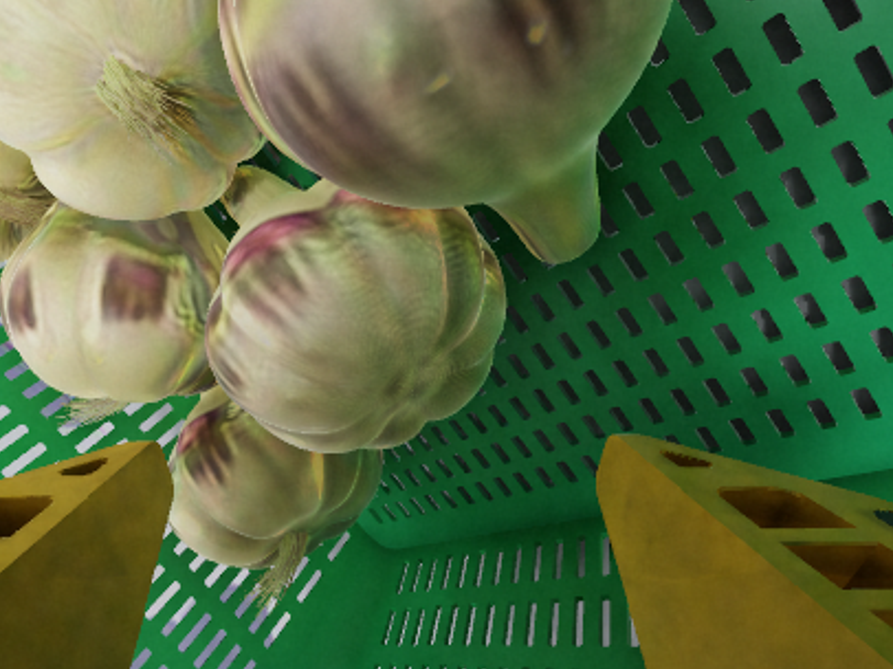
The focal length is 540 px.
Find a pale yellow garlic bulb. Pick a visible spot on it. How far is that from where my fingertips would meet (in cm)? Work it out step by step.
Where the fingertips would meet: pixel (383, 462), depth: about 9.9 cm
Pale yellow garlic bulb: pixel (423, 322), depth: about 9.0 cm
Ahead = object depth - fingertip depth = 9.0 - 9.9 = -0.9 cm
Right of the fingertips: about 0.7 cm
Down from the fingertips: about -2.5 cm
Distance = sqrt(ahead^2 + right^2 + down^2) = sqrt((-0.9)^2 + 0.7^2 + (-2.5)^2) = 2.7 cm
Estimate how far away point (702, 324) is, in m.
0.11
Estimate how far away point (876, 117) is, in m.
0.09
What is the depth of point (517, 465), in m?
0.16
